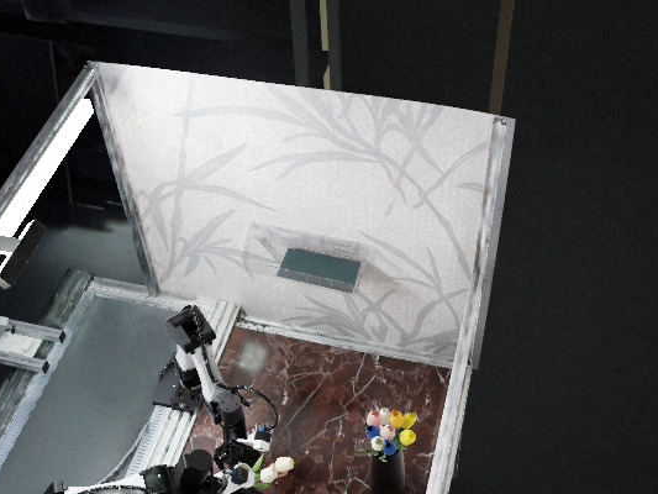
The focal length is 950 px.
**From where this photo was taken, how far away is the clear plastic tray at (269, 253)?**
8.9 ft

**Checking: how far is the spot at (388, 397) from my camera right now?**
9.1 ft

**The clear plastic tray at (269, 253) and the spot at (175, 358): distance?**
1.3 ft

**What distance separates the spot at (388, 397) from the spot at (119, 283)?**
3.2 ft

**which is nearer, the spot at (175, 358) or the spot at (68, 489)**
the spot at (68, 489)

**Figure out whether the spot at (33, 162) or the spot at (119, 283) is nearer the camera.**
the spot at (33, 162)

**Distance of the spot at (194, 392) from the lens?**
9.1 ft

